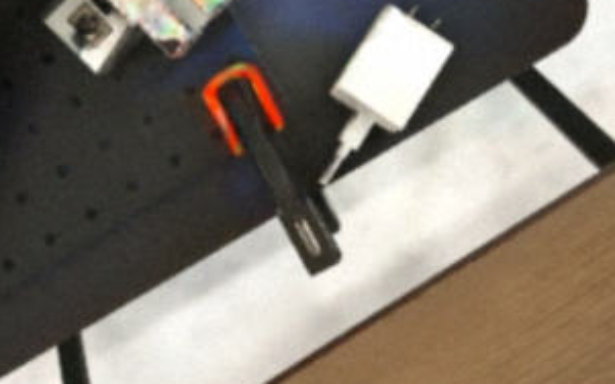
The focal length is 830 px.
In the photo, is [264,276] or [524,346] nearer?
[524,346]

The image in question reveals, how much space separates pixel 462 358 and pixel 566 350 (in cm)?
5.6

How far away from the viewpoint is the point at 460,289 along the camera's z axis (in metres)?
0.444

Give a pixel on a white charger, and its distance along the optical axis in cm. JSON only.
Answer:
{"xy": [415, 52], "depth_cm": 39.2}

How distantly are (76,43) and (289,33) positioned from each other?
104mm

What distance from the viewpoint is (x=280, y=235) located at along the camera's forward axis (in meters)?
1.161

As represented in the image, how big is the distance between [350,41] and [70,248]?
0.575ft

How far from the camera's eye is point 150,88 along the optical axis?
15.98 inches

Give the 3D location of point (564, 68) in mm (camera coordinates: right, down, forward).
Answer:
(350, -168, 1134)

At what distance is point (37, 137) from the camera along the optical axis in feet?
1.341

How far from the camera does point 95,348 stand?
1180 mm

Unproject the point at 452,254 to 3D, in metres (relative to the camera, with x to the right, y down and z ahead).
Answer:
(0.204, 0.087, 1.172)

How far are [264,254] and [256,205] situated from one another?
742mm

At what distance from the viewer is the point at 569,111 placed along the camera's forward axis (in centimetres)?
91.9

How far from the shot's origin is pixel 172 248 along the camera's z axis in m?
0.431

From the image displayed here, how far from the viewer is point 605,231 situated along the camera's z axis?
0.442 m

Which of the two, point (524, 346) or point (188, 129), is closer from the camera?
point (188, 129)

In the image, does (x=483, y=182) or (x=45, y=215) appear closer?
(x=45, y=215)
